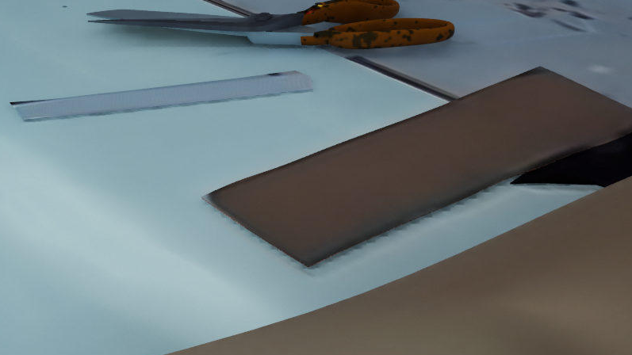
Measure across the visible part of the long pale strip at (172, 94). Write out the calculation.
Actual size ≈ 21.5 cm
Endpoints: (16, 112), (311, 79)
Size in the image = √((311 − 16)² + (112 − 79)²) = 297 px
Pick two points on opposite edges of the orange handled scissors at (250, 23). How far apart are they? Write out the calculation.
Actual size ≈ 27.3 cm
Endpoints: (104, 23), (451, 23)
Size in the image = 451 − 104 = 347 px
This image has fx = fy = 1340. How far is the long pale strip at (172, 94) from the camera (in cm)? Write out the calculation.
Distance from the camera = focal length × actual size / size in the image = 1340 × 21.5 / 297 = 97.0 cm
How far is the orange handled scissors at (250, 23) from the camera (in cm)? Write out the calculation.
Distance from the camera = focal length × actual size / size in the image = 1340 × 27.3 / 347 = 105.4 cm
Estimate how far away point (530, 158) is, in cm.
90.3
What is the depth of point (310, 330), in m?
0.48
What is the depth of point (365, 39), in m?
1.04
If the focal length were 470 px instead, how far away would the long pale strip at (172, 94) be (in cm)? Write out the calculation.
Distance from the camera = focal length × actual size / size in the image = 470 × 21.5 / 297 = 34.0 cm
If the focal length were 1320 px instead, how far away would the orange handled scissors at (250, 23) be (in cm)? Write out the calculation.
Distance from the camera = focal length × actual size / size in the image = 1320 × 27.3 / 347 = 103.9 cm
